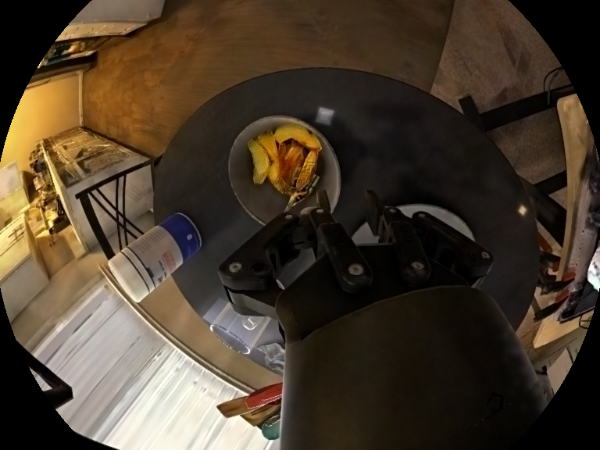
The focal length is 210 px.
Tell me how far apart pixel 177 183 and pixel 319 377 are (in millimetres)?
471

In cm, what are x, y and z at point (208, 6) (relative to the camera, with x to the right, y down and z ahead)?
(-57.2, -137.2, 71.9)

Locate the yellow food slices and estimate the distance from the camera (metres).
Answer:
[265,155], 0.249 metres

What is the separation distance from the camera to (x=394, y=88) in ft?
0.62

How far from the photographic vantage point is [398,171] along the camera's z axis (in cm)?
23.6

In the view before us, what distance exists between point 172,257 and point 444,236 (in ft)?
1.47

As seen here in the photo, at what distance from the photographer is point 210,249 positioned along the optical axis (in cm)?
46.5

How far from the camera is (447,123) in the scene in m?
0.18

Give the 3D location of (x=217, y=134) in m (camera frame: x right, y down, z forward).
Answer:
(-0.135, -0.147, 0.306)

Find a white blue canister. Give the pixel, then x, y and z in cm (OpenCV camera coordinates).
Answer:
[168, 242], at (-27.0, 3.6, 37.5)

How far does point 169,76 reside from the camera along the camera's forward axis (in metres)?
1.07

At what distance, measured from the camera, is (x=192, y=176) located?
1.222ft

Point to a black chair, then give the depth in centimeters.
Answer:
[87, 203], 61.6 centimeters

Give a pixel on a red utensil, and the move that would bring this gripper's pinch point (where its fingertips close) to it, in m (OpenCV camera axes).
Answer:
(264, 398), offset (-0.104, 0.348, 0.133)

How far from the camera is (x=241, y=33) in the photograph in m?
0.79

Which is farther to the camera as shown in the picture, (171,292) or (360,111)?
(171,292)

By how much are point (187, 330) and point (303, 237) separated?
52.82 inches

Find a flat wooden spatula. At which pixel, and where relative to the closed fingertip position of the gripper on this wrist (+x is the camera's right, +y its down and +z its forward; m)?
(236, 404), offset (-0.159, 0.363, 0.121)

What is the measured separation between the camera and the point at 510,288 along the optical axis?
0.23m

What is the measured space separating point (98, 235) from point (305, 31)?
1396mm

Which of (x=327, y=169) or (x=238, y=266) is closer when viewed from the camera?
(x=238, y=266)

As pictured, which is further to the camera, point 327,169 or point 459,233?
point 327,169
